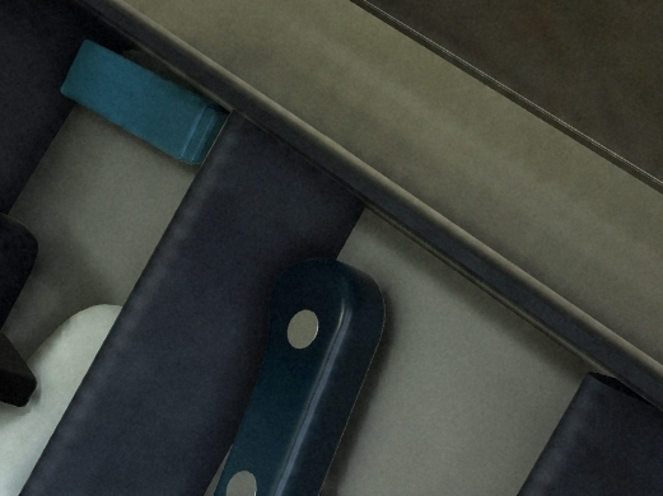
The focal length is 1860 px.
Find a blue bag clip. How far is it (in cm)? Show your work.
Pixel: (113, 82)
Edges: (128, 131), (157, 74)
Span in the image = sqrt((157 - 128)**2 + (131 - 74)**2) = 64 px
True span ~ 1.4 cm
Distance = focal length * true span / span in the image = 1860 * 1.4 / 64 = 40.7 cm
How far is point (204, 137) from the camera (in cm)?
40.5
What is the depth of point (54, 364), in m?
0.40
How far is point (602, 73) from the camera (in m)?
0.17
